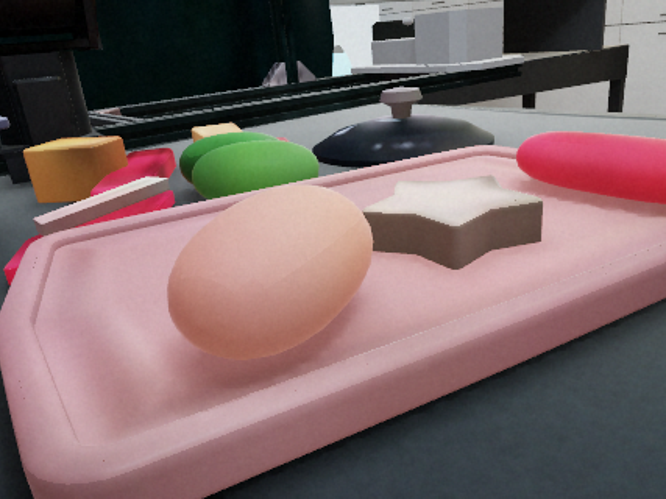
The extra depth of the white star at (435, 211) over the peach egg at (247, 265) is 2.3 in.
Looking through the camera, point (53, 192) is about 12.2 in away.
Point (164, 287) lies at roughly 6.4 in from the camera.
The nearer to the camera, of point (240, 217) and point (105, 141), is point (240, 217).
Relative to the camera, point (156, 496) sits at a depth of 3.6 in.
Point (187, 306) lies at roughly 4.0 in from the camera.
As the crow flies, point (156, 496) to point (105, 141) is 10.2 in.
